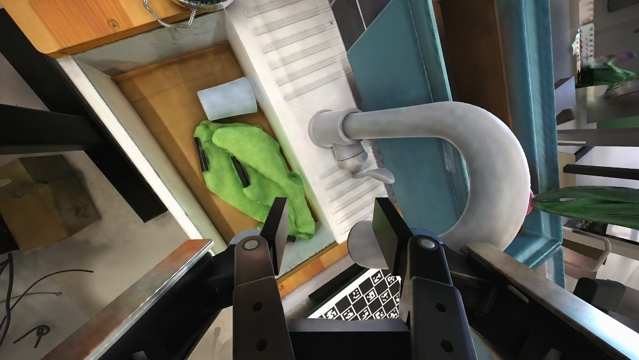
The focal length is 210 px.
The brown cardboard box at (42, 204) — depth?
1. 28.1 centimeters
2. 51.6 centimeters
2.
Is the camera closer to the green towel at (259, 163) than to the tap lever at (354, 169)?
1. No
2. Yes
1.
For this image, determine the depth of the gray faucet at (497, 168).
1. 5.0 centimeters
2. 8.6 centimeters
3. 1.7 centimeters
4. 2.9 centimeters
2.
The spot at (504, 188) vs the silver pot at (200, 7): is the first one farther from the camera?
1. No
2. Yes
1.
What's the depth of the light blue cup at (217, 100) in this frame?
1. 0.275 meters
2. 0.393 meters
1.
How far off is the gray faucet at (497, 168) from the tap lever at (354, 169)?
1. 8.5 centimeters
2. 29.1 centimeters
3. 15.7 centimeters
3.
